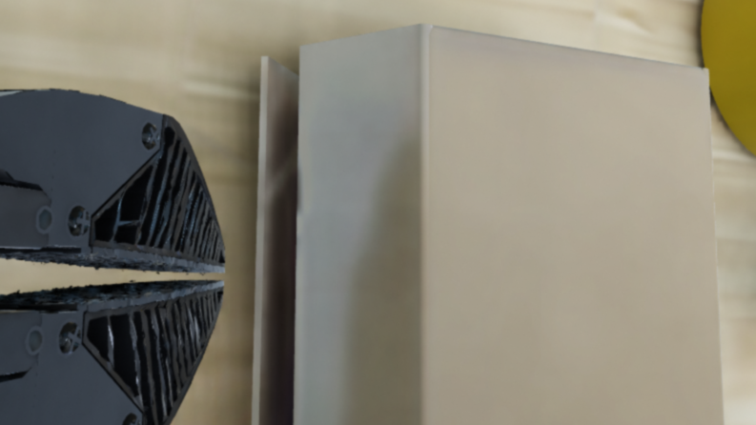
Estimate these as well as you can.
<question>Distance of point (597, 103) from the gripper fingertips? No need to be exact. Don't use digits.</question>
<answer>fourteen centimetres</answer>
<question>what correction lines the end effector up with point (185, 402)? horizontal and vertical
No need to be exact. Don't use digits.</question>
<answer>left by five centimetres, down by four centimetres</answer>
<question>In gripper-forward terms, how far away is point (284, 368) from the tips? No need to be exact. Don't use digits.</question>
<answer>ten centimetres</answer>
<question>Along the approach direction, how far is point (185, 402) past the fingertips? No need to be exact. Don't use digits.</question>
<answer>nine centimetres</answer>
